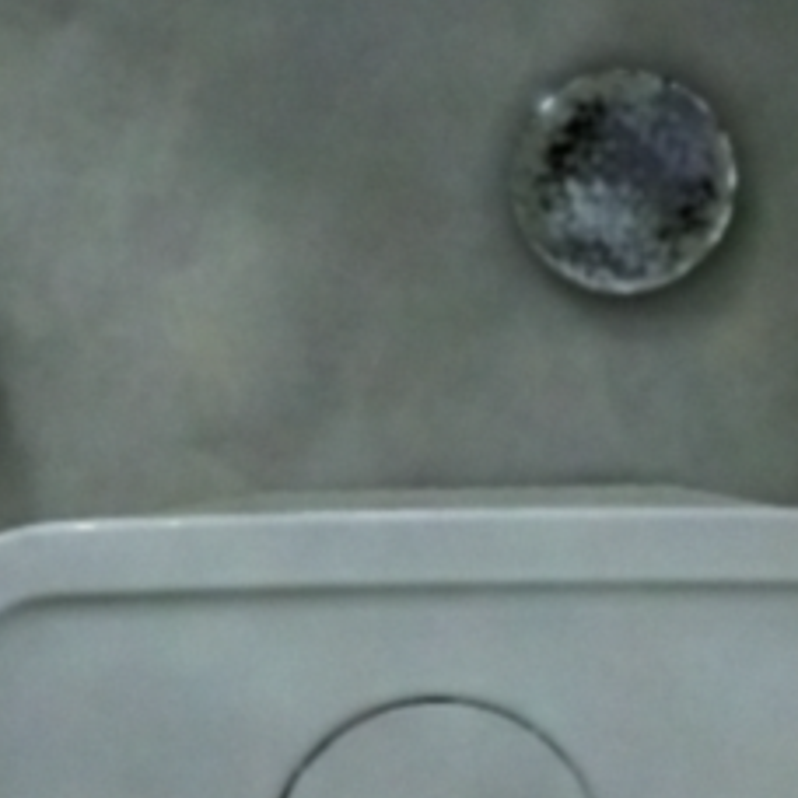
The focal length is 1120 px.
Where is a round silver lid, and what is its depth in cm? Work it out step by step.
Pixel: (593, 152)
Edge pixels: (511, 182), (735, 182)
Apparent span = 735 − 511 = 224 px
True span ≈ 6.3 cm
Depth = focal length × true span ÷ apparent span = 1120 × 6.3 ÷ 224 = 31.5 cm
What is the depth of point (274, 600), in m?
0.168
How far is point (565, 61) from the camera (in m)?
0.334
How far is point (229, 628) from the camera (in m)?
0.168
